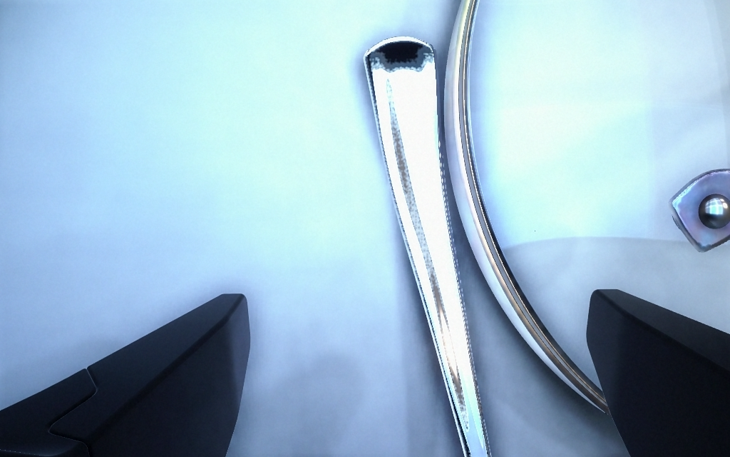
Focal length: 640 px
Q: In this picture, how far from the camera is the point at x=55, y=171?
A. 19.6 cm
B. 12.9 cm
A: B
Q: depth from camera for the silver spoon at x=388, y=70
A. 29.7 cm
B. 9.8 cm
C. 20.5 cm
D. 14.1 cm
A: D
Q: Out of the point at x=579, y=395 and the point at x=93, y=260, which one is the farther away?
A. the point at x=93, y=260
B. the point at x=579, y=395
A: B
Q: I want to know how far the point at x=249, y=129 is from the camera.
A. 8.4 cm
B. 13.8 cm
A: B
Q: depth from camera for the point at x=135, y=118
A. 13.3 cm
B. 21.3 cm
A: A
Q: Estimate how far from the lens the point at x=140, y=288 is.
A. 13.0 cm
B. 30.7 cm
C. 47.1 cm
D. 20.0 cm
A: A
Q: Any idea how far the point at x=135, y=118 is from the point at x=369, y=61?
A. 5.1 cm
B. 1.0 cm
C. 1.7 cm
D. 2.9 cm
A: A
